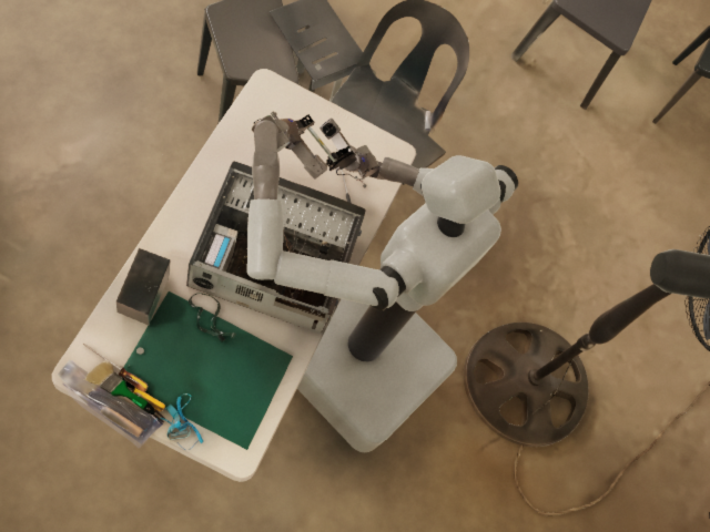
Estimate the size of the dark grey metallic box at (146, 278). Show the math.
Real size ≈ 19.0 cm
Edge pixels: (130, 317), (156, 255)
Apparent size = √((156 − 130)² + (317 − 255)²) = 67 px
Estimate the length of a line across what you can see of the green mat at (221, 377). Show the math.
Real size ≈ 40.7 cm
Edge pixels: (142, 336), (270, 403)
Apparent size = √((270 − 142)² + (403 − 336)²) = 144 px
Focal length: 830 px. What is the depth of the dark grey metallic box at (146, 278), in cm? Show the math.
Distance = focal length × real size ÷ apparent size = 830 × 19.0 ÷ 67 = 235.4 cm
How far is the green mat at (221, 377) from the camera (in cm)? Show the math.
Distance = focal length × real size ÷ apparent size = 830 × 40.7 ÷ 144 = 234.6 cm
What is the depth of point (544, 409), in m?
3.269
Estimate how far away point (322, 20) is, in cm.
330.0
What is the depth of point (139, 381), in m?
2.258
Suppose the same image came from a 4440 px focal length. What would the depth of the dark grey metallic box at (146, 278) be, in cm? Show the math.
Distance = focal length × real size ÷ apparent size = 4440 × 19.0 ÷ 67 = 1259.1 cm
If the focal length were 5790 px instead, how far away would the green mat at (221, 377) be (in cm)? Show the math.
Distance = focal length × real size ÷ apparent size = 5790 × 40.7 ÷ 144 = 1636.5 cm
